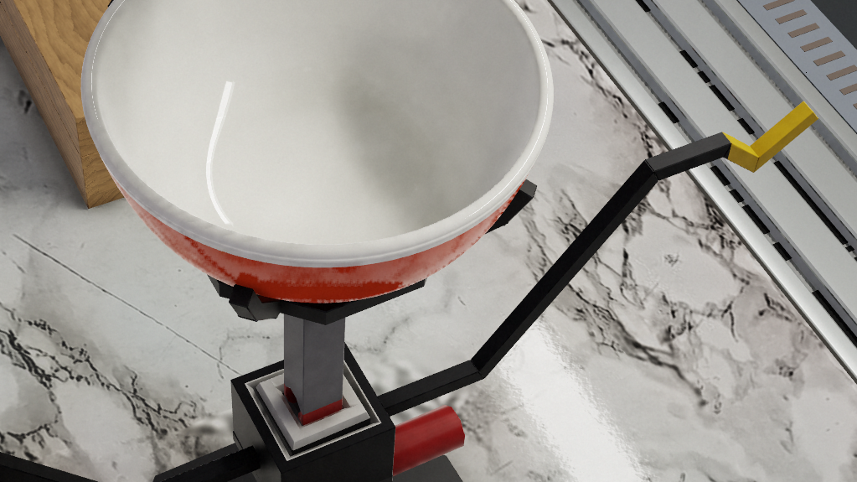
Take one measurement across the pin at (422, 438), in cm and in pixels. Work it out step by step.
Real span ~ 1.6 cm
Edge pixels: (413, 417), (431, 459)
Span in pixels = sqrt((431 - 413)**2 + (459 - 417)**2) = 46 px
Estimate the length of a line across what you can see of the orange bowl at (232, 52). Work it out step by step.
Real span ~ 11.5 cm
Edge pixels: (82, 105), (549, 128)
Span in pixels = sqrt((549 - 82)**2 + (128 - 105)**2) = 468 px
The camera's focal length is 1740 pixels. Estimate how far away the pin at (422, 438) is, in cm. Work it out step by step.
Depth = focal length * real span / span in pixels = 1740 * 1.6 / 46 = 60.5 cm
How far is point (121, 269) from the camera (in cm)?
75.7
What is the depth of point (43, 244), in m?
0.76
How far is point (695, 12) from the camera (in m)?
0.91
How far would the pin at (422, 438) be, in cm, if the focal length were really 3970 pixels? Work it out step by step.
Depth = focal length * real span / span in pixels = 3970 * 1.6 / 46 = 138.1 cm
